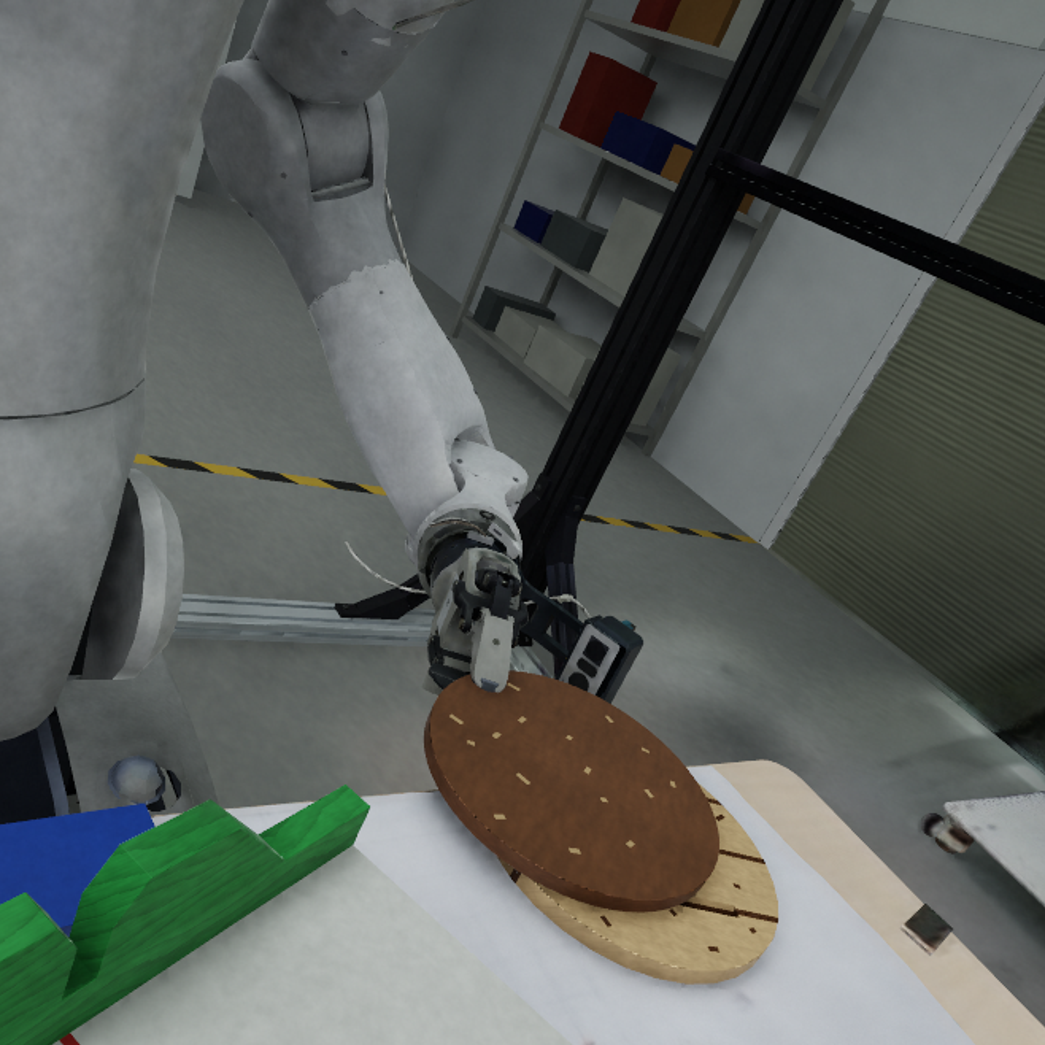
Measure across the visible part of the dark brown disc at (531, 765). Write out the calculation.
True size: about 16.5 cm
Edges: (435, 701), (705, 881)
Size in the image = sqrt((705 - 435)^2 + (881 - 701)^2) = 324 px
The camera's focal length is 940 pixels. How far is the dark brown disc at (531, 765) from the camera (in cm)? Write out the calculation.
Depth = focal length * true size / size in the image = 940 * 16.5 / 324 = 47.9 cm
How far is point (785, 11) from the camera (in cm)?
144.8
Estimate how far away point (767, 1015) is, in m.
0.437
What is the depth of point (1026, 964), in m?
1.737
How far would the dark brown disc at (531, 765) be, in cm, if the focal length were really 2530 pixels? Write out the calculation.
Depth = focal length * true size / size in the image = 2530 * 16.5 / 324 = 128.8 cm
